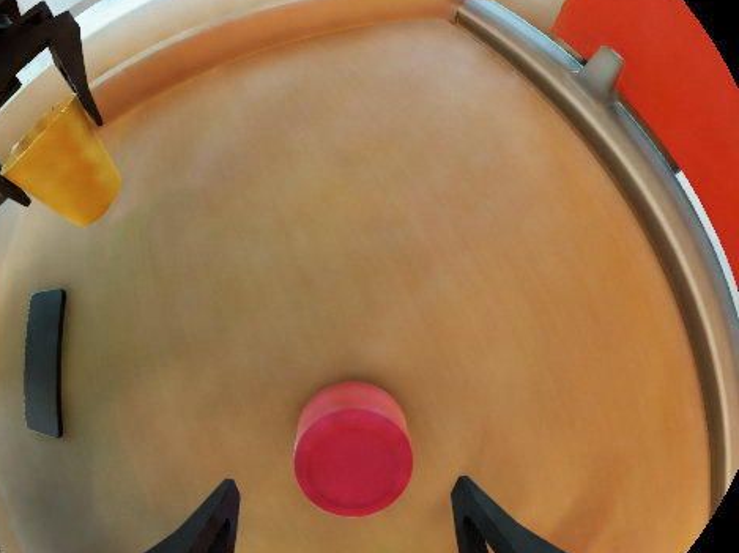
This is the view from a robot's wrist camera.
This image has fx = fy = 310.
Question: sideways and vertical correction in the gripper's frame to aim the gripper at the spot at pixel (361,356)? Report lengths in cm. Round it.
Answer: Shift 1 centimetre to the right and 2 centimetres down.

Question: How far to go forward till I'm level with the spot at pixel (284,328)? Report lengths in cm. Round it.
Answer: 13 centimetres.

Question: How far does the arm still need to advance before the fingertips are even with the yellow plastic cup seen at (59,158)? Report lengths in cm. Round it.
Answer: 8 centimetres.

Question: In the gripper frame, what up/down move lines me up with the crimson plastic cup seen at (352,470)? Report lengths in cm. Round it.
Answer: Down: 1 centimetre.

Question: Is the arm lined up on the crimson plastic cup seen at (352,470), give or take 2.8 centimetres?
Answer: Yes.

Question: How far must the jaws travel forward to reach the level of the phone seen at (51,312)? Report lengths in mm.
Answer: 138 millimetres.

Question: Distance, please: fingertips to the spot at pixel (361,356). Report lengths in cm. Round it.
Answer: 12 centimetres.

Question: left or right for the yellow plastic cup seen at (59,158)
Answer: Left.

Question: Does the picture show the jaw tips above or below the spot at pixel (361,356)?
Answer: In the picture, the jaw tips are below the spot at pixel (361,356).

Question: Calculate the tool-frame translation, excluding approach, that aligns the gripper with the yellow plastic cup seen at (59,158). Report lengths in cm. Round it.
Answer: Left: 17 centimetres / up: 13 centimetres.

